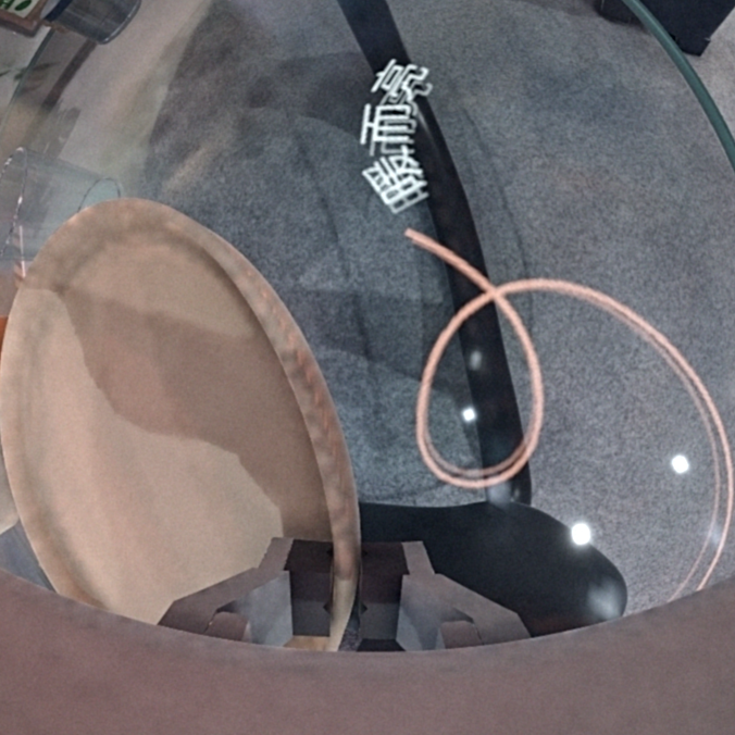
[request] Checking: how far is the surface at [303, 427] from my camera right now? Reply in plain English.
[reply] Approximately 91 millimeters.
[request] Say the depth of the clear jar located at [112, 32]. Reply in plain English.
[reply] The depth is 174 millimeters.
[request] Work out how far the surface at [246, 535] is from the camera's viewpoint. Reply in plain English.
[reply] It's about 101 millimeters away.
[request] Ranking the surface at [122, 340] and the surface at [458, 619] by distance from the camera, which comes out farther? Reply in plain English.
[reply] Farther: the surface at [122, 340]
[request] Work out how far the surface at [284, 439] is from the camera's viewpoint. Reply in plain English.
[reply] It's about 94 millimeters away.
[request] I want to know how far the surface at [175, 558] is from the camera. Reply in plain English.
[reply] I'd say 113 millimeters.
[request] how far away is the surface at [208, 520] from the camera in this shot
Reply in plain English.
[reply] About 105 millimeters.
